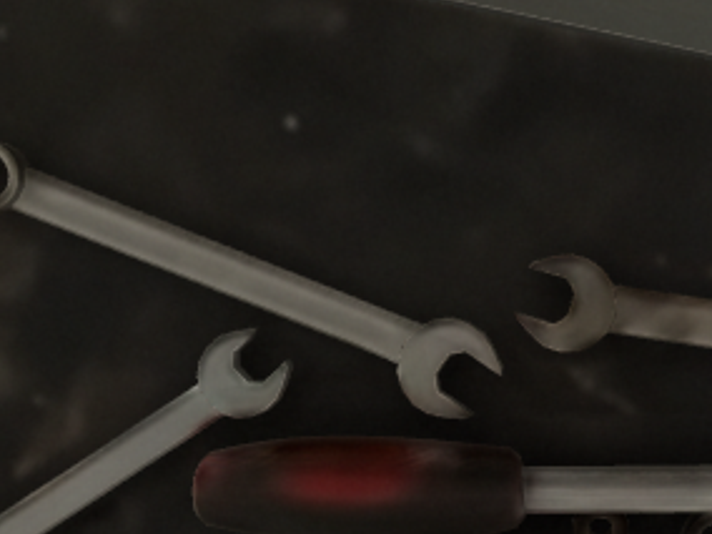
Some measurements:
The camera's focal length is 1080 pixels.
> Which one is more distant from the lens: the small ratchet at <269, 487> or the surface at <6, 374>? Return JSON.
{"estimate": "surface at <6, 374>"}
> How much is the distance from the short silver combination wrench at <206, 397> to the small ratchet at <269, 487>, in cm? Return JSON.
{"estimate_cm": 3.0}
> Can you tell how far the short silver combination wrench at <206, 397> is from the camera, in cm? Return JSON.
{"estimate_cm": 23.4}
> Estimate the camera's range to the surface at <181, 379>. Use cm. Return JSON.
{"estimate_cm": 24.0}
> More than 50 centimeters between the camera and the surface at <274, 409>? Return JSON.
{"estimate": false}
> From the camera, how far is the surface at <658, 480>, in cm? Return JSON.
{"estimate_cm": 20.8}
